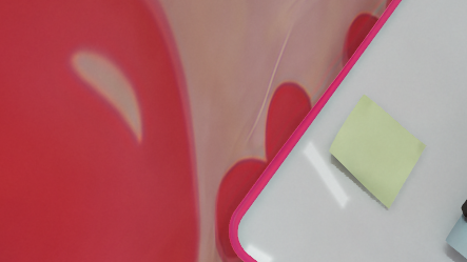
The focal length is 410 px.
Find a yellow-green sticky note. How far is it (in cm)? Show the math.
Pixel: (390, 156)
Edges: (343, 123), (407, 177)
Span in the image = √((407 - 343)² + (177 - 123)²) = 84 px
Actual span ≈ 7.6 cm
Distance from the camera = focal length × actual span / span in the image = 410 × 7.6 / 84 = 37.1 cm
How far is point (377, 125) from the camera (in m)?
0.37
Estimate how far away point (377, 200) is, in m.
0.36
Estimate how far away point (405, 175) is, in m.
0.36
